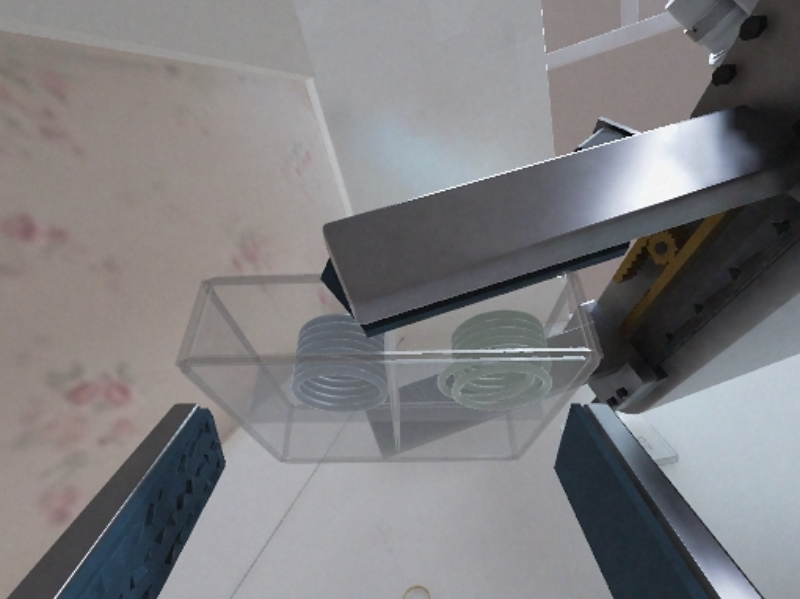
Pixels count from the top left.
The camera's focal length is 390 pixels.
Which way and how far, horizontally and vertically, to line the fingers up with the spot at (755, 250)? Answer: Right: 9.0 centimetres, then up: 3.8 centimetres
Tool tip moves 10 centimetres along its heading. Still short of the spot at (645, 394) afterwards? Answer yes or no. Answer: No
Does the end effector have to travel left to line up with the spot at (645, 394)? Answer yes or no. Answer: No
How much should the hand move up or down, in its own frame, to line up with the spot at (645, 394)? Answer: Down: 2.3 centimetres
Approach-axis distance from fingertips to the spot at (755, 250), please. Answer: 2.6 centimetres
